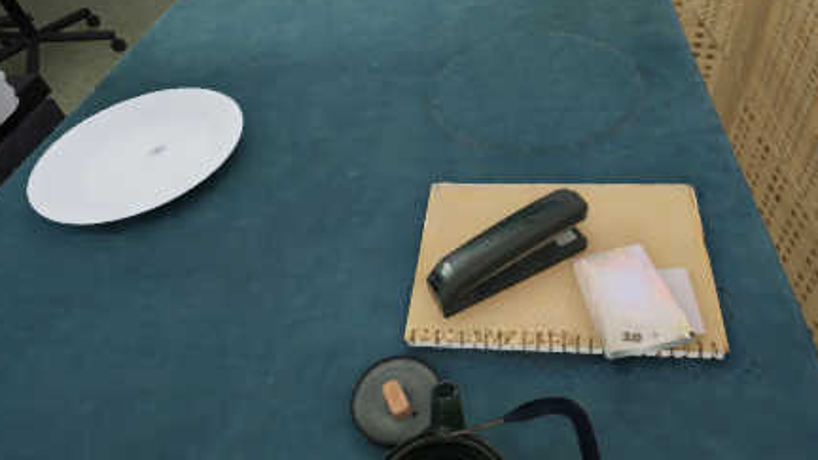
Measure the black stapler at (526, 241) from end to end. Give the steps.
Physical size ≈ 12.3 cm
Opposite edges: (428, 291), (588, 211)
Size in the image = √((588 − 428)² + (291 − 211)²) = 179 px
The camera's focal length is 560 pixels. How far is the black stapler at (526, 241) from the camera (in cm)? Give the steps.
Distance from the camera = focal length × physical size / size in the image = 560 × 12.3 / 179 = 38.5 cm
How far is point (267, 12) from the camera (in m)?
0.794
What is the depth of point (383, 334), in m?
0.396
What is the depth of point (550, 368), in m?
0.364
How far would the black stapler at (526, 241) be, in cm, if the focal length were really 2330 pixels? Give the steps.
Distance from the camera = focal length × physical size / size in the image = 2330 × 12.3 / 179 = 160.1 cm
